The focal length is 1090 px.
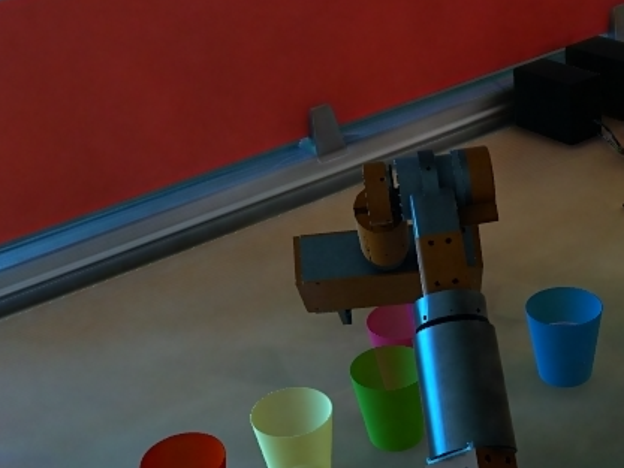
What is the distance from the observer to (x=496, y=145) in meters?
1.67

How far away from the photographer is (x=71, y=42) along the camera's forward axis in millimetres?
1368

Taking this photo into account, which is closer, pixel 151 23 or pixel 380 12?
pixel 151 23

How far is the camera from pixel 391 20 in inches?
63.45

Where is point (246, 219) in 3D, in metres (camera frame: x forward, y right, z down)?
(1.548, -0.094, -0.021)

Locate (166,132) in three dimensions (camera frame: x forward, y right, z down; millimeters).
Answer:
(1479, -197, -138)

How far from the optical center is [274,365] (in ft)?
3.98

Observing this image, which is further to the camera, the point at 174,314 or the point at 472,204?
the point at 174,314

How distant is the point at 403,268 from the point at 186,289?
0.55m

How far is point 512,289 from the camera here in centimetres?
129.5

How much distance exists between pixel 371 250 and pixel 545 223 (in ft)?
2.07

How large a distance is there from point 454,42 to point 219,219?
477mm

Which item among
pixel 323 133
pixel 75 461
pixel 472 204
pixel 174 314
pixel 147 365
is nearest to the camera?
pixel 472 204

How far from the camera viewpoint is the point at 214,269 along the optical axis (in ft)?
4.70

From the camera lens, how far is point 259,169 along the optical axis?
62.06 inches

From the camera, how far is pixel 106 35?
54.69 inches

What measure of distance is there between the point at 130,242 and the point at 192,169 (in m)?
0.14
